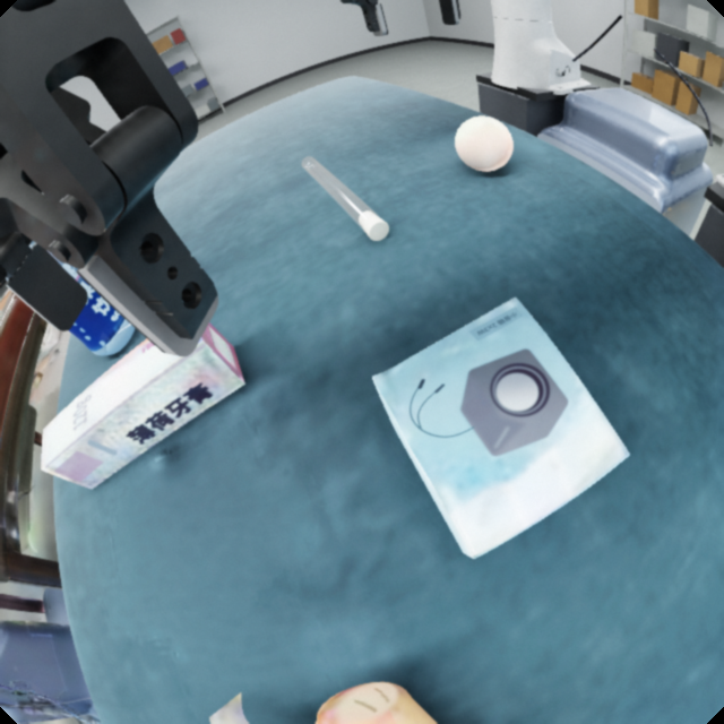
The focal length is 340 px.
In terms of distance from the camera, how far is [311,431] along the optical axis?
22.0 centimetres

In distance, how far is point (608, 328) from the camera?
0.203 m

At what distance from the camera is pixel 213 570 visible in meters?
0.184

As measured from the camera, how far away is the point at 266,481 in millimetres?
209

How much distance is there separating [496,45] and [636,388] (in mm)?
651

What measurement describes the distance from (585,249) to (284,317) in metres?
0.265

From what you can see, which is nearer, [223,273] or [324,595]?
[324,595]

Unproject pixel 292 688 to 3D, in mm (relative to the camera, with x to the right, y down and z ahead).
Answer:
(-41, 192, 135)

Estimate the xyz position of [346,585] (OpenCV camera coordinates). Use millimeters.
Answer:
(-9, 126, 166)

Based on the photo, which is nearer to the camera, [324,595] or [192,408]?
[324,595]

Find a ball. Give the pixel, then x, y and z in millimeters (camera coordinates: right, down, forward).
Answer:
(488, 136), at (125, -224, 276)

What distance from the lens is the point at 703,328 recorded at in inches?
7.02

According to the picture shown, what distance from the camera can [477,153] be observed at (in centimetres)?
29.1

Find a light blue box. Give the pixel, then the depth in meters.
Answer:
[481,445], 0.122 meters

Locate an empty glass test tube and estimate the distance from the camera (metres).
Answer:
(355, 206), 0.303 metres

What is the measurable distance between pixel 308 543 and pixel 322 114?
683 millimetres

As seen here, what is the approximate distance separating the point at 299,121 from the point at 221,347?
1.815 feet

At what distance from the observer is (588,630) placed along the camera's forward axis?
0.117m

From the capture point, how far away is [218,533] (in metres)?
0.197
